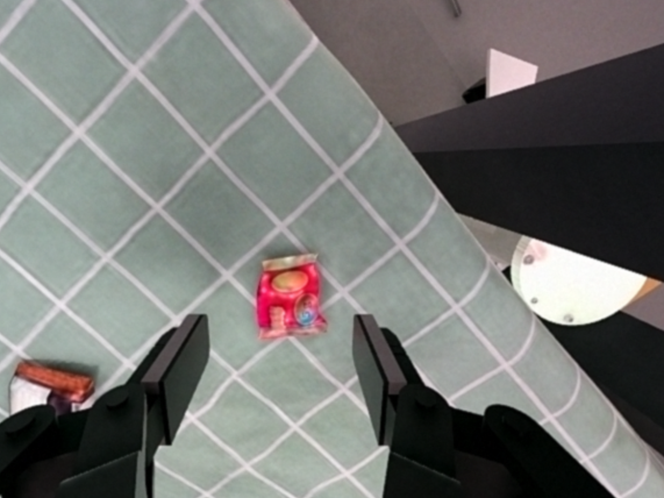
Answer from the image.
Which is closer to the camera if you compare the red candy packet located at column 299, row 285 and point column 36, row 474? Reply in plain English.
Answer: Pretty sure it's point column 36, row 474.
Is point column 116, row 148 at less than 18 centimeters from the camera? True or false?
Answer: true
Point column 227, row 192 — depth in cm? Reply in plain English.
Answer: Approximately 12.5 centimeters.
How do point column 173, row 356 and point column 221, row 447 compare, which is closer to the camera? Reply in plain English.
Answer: Closer: point column 173, row 356
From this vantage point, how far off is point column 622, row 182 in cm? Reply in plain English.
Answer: About 22.3 centimeters.
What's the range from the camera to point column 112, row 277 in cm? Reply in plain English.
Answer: Depth: 13.1 centimeters.
